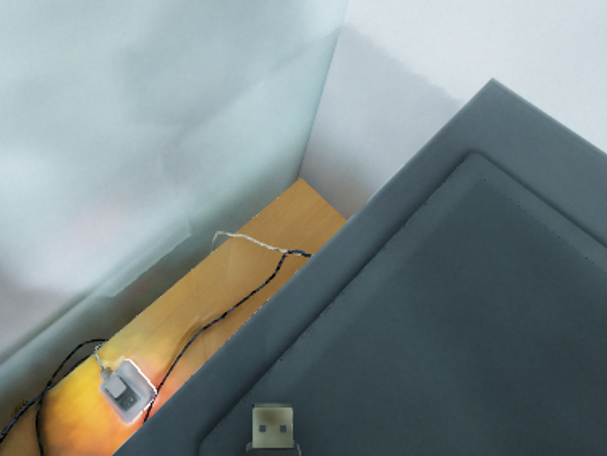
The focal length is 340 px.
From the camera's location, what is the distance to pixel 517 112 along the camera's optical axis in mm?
218

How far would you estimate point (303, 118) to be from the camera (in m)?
0.61

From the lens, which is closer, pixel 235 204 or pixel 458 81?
pixel 458 81

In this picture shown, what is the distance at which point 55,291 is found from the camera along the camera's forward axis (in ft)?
1.34

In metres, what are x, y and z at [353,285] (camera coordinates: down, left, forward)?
(0.026, -0.022, 0.166)

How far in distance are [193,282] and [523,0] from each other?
1.634ft

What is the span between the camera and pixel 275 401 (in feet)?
0.48

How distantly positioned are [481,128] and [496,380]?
0.13m

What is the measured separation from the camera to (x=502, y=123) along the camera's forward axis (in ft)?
0.70

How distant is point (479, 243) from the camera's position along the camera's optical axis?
7.22 inches

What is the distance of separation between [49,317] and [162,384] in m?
0.18

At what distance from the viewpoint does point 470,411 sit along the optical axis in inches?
6.19

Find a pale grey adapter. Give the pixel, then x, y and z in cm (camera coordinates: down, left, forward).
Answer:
[136,396], at (21.5, 21.5, 42.8)

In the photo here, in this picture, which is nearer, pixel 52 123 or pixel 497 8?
pixel 52 123

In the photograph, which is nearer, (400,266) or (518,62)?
(400,266)

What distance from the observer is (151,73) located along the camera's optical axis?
10.69 inches

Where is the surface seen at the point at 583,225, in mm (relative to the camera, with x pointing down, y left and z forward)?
(-2, -141, 198)

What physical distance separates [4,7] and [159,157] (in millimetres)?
212
